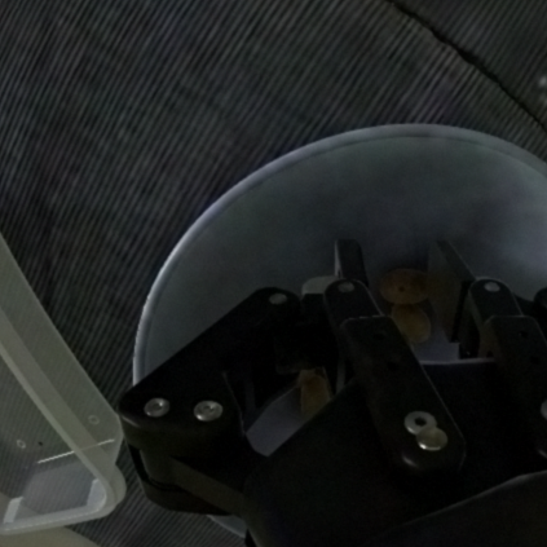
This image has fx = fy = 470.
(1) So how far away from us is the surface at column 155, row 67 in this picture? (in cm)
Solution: 16.2 cm
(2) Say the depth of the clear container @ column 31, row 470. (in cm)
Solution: 22.4 cm
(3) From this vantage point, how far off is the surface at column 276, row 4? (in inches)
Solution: 6.0 in
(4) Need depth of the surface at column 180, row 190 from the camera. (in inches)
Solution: 7.0 in
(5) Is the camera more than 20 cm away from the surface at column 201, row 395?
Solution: No
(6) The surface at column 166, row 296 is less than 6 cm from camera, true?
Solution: No
